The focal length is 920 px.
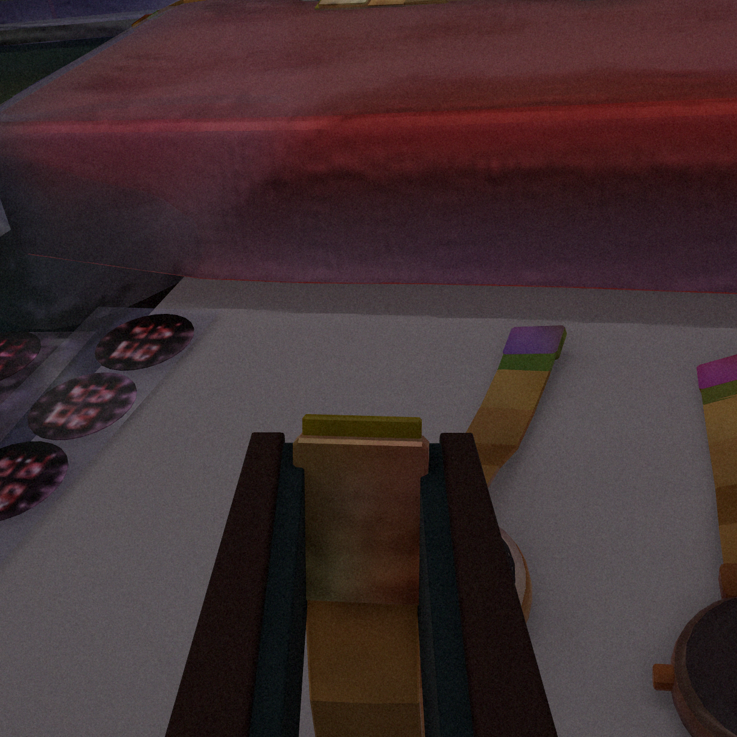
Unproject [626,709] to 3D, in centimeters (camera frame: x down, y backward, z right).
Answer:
(6.2, -16.8, 4.7)

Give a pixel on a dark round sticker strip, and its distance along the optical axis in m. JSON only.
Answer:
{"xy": [87, 403], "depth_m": 0.273}

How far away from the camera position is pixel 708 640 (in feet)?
0.541

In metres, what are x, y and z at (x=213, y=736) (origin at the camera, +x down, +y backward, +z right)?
(0.033, -0.083, -0.014)

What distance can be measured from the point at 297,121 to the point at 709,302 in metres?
0.134

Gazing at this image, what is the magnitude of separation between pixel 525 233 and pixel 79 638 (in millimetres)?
160

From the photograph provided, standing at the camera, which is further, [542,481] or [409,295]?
[409,295]

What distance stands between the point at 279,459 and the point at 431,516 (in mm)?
21

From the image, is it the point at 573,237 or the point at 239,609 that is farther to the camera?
the point at 573,237

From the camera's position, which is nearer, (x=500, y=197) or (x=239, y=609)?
(x=239, y=609)

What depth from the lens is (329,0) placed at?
37.3cm

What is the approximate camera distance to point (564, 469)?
0.730 ft

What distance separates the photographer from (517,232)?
10.45 inches

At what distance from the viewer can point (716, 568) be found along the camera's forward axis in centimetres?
19.1

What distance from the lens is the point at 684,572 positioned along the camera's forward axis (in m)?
0.192

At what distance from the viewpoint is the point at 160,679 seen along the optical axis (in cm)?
18.8

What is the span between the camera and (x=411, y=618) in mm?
121

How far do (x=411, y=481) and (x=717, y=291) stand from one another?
0.566 ft
